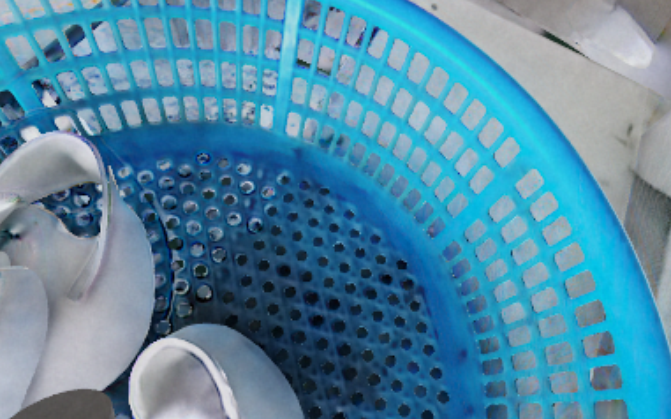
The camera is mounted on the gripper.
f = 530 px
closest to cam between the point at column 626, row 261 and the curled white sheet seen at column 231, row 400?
The point at column 626, row 261.
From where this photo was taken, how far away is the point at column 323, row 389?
365mm.
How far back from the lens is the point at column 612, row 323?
267mm.
